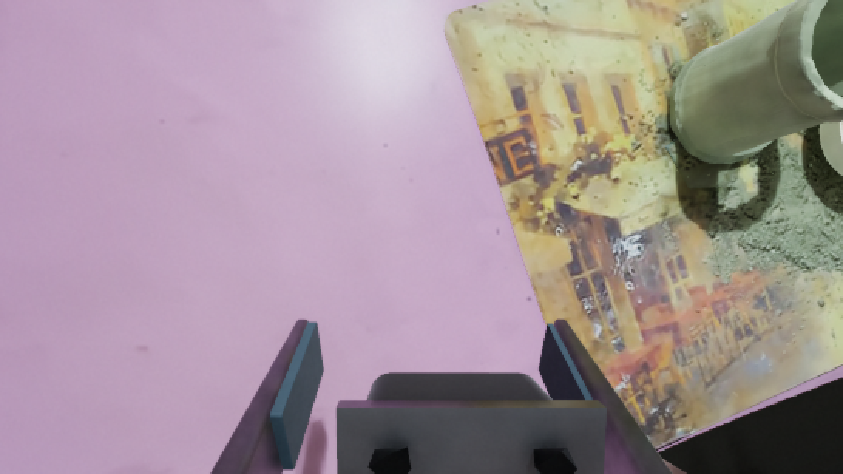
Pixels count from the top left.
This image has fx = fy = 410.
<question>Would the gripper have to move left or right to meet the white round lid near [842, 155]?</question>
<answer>Right</answer>
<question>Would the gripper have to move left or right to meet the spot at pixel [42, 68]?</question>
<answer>Left</answer>
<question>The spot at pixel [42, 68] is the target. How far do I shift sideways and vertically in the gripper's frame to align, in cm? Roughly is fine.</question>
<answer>Left 20 cm, up 8 cm</answer>
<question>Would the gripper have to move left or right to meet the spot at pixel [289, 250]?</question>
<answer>Left</answer>
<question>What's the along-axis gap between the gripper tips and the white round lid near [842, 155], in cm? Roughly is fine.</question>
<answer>14 cm</answer>
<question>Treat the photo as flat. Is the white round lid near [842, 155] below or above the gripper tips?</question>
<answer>Above</answer>
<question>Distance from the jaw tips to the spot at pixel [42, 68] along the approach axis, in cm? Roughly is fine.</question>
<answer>13 cm</answer>
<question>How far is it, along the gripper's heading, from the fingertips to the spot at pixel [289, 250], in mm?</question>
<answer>100 mm</answer>
